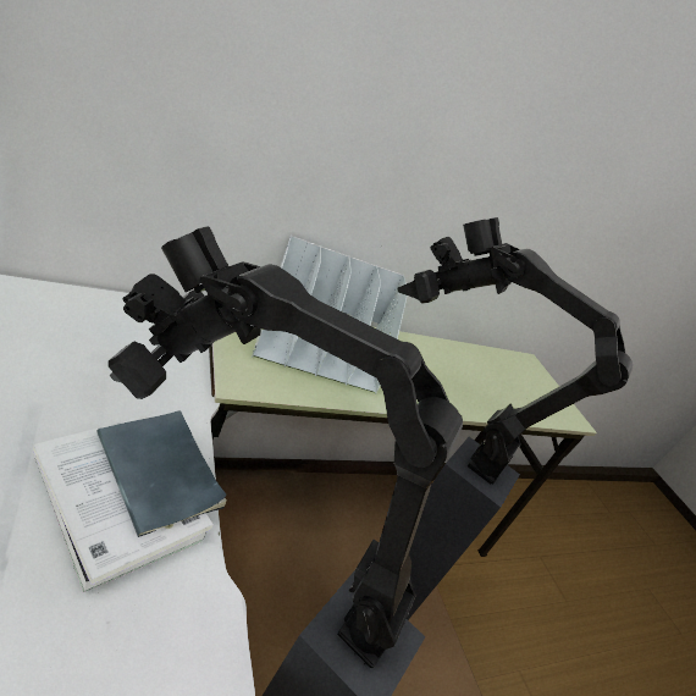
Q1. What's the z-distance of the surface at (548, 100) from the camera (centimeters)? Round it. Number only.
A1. 129

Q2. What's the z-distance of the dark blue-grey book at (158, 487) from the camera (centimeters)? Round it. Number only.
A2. 82

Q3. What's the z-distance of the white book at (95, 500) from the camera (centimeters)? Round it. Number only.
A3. 78

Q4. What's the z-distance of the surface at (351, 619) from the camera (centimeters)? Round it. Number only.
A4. 72

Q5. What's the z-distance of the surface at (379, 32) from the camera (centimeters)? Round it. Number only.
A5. 109

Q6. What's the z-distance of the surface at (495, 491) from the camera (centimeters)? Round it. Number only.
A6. 108

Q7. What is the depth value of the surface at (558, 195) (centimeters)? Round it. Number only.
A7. 149

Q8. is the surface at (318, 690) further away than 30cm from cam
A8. yes

